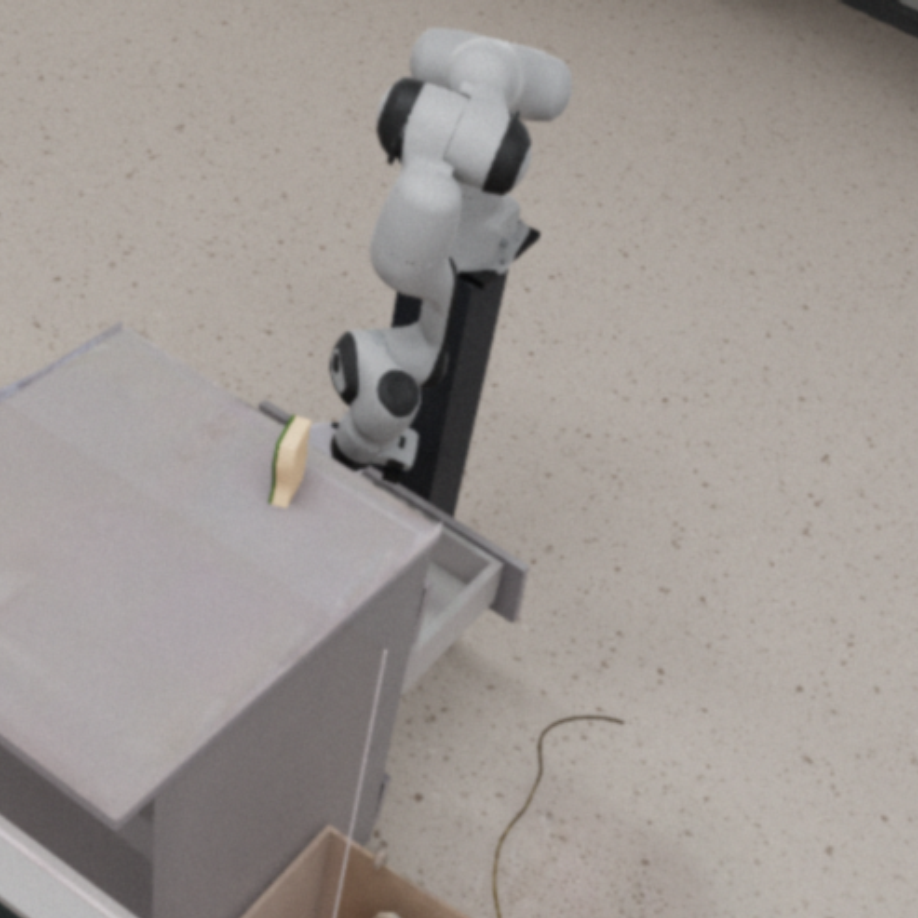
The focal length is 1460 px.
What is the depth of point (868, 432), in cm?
382.7
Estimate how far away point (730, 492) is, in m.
3.56
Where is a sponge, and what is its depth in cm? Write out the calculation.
Location: (285, 470)
Edge pixels: (282, 506), (295, 415)
Size in pixels = √((295 − 282)² + (506 − 415)²) = 92 px
Real size ≈ 12.9 cm
Distance from the camera = focal length × real size / size in pixels = 1460 × 12.9 / 92 = 204.7 cm
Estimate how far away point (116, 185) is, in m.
3.91
